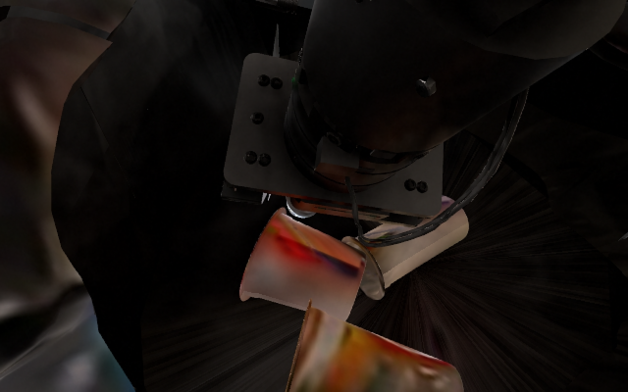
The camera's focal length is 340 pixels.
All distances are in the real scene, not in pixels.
Let me check the distance from pixel (371, 202) to pixel (375, 361).
7.4 centimeters

Between pixel (320, 45) and pixel (578, 148), what's the distance?
32.8 centimeters

Range to pixel (301, 276)?
19.0 centimeters

For the log: distance between pixel (301, 276) and pixel (192, 296)?
8.5 centimeters

How far is pixel (192, 296) from me, looking through this camera?
22.8 centimeters

Compute the depth difference, pixel (292, 273) minus pixel (375, 361).
2.9 centimeters

please estimate depth for pixel (320, 45)
8.3 centimeters

